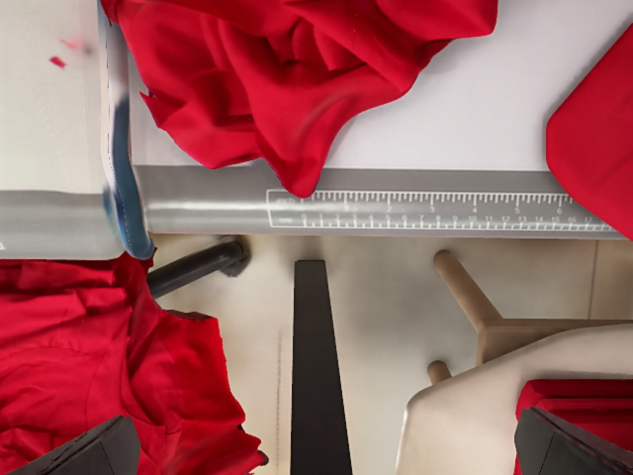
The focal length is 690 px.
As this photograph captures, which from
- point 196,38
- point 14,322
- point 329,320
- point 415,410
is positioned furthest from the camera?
point 329,320

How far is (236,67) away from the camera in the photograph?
12.78 inches

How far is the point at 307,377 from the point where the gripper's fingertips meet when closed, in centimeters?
61.3

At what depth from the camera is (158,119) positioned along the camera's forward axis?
0.344 m

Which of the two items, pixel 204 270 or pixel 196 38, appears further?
pixel 204 270

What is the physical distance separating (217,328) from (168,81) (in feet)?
1.515

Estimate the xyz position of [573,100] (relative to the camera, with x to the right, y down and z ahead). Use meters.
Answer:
(0.145, -0.078, 0.390)

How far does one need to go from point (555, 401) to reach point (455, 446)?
11.9 centimetres

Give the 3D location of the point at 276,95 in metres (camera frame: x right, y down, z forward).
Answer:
(-0.020, -0.069, 0.336)

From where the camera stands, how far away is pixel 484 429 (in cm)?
74.0

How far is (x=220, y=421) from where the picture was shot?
2.565 ft

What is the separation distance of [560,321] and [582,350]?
0.106 meters

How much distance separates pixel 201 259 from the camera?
1139 millimetres

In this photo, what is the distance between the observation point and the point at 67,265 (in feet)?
2.006

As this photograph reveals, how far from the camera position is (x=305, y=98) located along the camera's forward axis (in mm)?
347

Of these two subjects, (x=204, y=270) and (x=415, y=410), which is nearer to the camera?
(x=415, y=410)

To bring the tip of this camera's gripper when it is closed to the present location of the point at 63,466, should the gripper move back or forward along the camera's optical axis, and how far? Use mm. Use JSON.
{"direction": "back", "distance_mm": 33}

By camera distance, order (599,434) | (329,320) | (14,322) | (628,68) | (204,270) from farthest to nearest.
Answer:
(204,270)
(329,320)
(599,434)
(14,322)
(628,68)

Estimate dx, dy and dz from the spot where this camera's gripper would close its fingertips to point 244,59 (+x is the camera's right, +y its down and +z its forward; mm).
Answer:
(-35, -118, 183)

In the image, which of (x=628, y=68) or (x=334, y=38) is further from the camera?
(x=628, y=68)

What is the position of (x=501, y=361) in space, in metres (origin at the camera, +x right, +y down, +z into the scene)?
(0.203, 0.136, 0.753)

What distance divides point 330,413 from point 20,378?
0.983 ft

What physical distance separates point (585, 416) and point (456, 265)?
0.427 meters

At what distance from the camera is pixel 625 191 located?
1.323 feet

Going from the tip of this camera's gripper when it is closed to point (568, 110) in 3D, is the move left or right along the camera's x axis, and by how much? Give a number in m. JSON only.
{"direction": "right", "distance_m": 0.141}

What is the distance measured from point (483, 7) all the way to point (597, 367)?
51.6 centimetres

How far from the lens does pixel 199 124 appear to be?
1.140 ft
